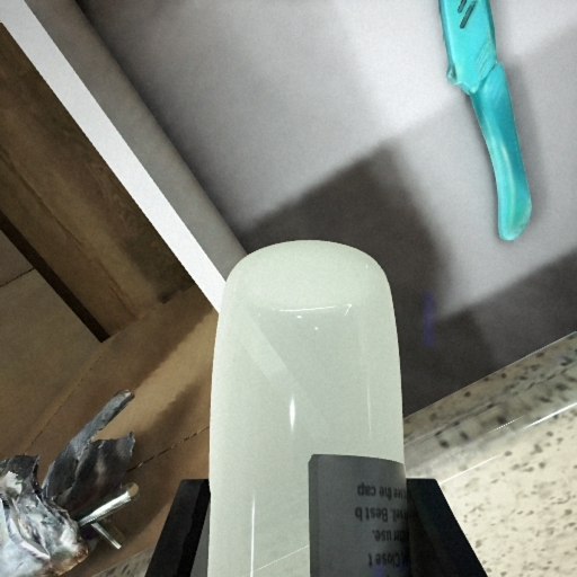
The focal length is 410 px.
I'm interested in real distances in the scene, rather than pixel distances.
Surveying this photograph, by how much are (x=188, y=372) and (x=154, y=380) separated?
0.236 ft

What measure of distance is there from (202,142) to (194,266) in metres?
0.098

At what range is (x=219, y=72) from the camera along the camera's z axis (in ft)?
0.786

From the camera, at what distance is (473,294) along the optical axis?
29.3cm

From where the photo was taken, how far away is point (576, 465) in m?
0.167

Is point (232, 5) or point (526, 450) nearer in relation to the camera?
point (526, 450)

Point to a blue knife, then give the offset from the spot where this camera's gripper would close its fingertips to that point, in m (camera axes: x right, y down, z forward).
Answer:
(496, 111), offset (0.116, -0.152, 0.149)

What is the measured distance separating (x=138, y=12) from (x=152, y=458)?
335 millimetres

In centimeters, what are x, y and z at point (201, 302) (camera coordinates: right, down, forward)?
(-15.8, 2.5, 74.9)

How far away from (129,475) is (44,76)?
31.9cm

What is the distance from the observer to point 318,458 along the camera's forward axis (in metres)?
0.071

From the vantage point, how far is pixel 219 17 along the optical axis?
0.755 ft

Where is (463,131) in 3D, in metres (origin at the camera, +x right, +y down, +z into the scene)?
(0.108, -0.097, 0.255)

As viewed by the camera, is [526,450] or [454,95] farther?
[454,95]

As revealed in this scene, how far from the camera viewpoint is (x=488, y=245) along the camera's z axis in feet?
0.921

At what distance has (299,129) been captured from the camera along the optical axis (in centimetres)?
25.1

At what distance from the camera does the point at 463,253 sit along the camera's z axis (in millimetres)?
282

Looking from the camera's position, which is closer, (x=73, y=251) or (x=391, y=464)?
(x=391, y=464)
